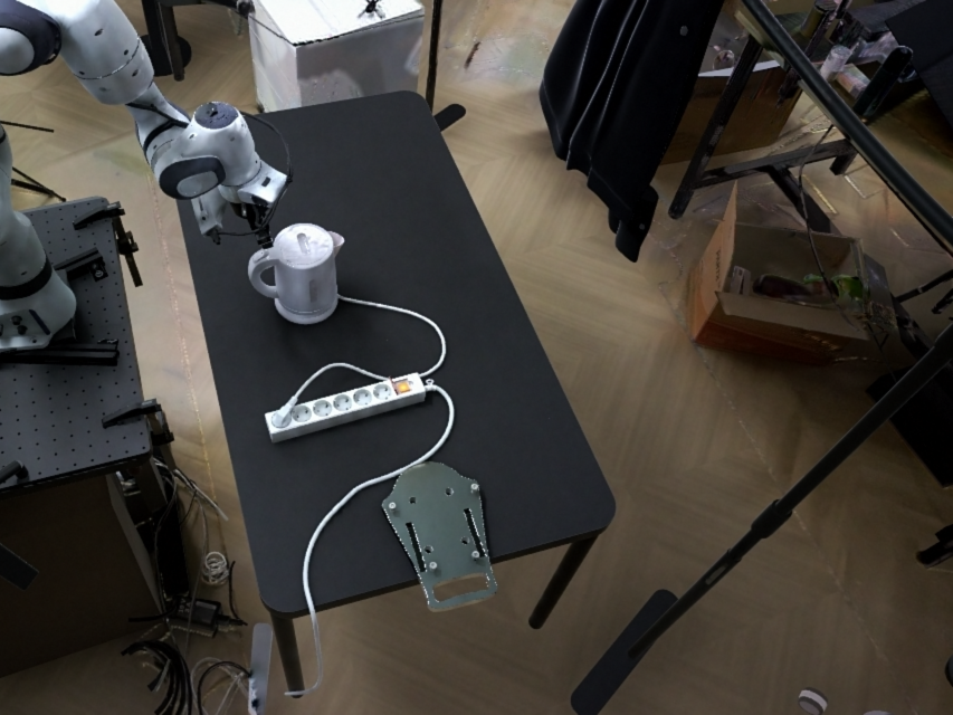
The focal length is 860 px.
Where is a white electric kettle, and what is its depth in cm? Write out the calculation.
Location: (304, 284)
Opposite edges: (288, 311), (300, 223)
Apparent size = √((300 - 288)² + (311 - 223)²) = 89 px
True size ≈ 19.1 cm
Depth = focal length · true size / apparent size = 860 · 19.1 / 89 = 184.6 cm
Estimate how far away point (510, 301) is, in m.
1.909
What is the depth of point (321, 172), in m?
2.117
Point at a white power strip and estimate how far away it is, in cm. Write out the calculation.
Location: (327, 408)
Opposite edges: (268, 427), (433, 381)
Apparent size = √((433 - 268)² + (427 - 381)²) = 171 px
True size ≈ 35.1 cm
Depth = focal length · true size / apparent size = 860 · 35.1 / 171 = 176.5 cm
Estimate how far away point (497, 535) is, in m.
1.596
